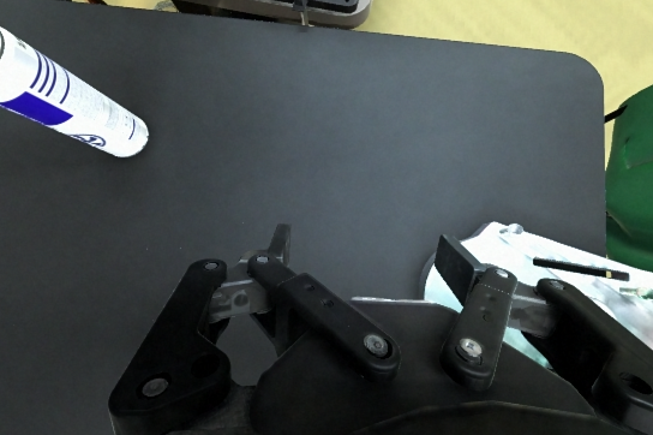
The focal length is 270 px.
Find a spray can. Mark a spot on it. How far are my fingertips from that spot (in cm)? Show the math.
Where the fingertips would meet: pixel (361, 235), depth ≈ 17.0 cm
Spray can: pixel (13, 84), depth ≈ 22.7 cm
Forward = object depth - fingertip depth = 22.7 - 17.0 = 5.7 cm
Right of the fingertips ≈ -28.4 cm
Down from the fingertips ≈ -11.8 cm
Total distance = √(forward² + right² + down²) = √(5.7² + (-28.4)² + (-11.8)²) = 31.3 cm
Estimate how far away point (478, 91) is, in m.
0.366
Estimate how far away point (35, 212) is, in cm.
36.6
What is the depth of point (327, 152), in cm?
36.1
